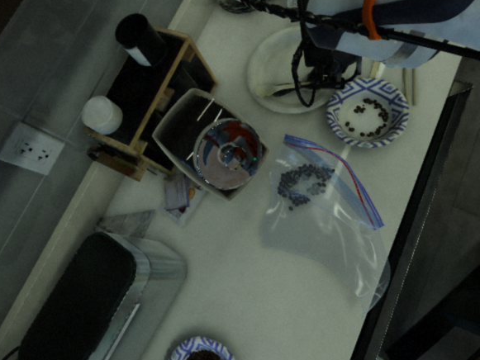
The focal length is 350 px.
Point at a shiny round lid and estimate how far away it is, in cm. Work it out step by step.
Pixel: (218, 163)
Opposite edges: (202, 179), (252, 128)
Size in pixels = sqrt((252 - 202)^2 + (179 - 128)^2) = 71 px
True size ≈ 12.8 cm
Distance from the camera = focal length * true size / size in pixels = 350 * 12.8 / 71 = 63.1 cm
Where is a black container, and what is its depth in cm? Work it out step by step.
Pixel: (135, 38)
Opposite edges: (125, 17), (160, 65)
Size in pixels = sqrt((160 - 125)^2 + (65 - 17)^2) = 59 px
True size ≈ 10.9 cm
Distance from the camera = focal length * true size / size in pixels = 350 * 10.9 / 59 = 64.7 cm
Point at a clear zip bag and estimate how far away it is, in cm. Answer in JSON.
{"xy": [343, 240], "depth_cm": 61.6}
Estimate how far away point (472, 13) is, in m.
0.261
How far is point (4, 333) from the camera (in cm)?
70.6
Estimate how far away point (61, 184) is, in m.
0.726
